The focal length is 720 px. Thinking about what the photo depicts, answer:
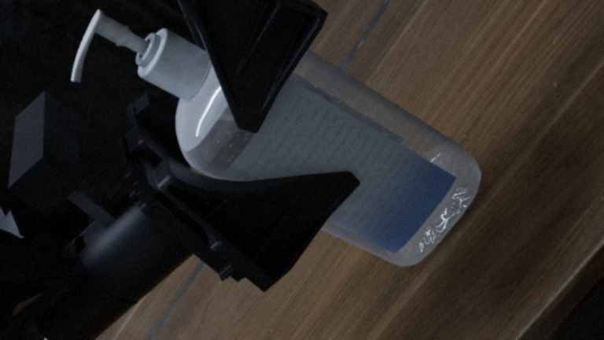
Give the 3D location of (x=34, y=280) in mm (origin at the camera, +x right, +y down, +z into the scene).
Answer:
(-144, 60, 387)

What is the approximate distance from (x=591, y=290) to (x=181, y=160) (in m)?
0.290

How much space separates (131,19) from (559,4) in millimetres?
648

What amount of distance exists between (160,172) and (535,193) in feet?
0.968

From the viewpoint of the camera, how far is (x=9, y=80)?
1.053 m

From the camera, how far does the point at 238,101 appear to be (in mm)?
380

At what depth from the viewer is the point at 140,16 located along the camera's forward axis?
1050 millimetres

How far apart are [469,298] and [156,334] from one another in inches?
21.87

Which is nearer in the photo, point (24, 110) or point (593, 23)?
point (24, 110)

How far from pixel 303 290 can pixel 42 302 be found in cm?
35.5

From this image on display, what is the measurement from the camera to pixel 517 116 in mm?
588

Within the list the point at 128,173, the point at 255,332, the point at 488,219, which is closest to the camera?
the point at 128,173

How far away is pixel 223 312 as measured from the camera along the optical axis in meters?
0.847

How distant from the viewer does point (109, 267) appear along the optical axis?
427mm

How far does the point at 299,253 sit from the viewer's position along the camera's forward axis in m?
0.426

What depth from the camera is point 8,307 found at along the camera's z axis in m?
0.372

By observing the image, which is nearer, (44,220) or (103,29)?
(103,29)

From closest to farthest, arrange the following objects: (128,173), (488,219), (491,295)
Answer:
(128,173) → (491,295) → (488,219)

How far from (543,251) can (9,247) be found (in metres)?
0.351

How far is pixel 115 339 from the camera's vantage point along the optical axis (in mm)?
1088

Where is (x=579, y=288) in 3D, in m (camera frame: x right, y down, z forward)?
(0.187, 0.080, 0.483)

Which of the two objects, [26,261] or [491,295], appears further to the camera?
[491,295]

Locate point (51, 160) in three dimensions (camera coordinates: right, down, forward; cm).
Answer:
(-12.9, -0.5, 36.8)
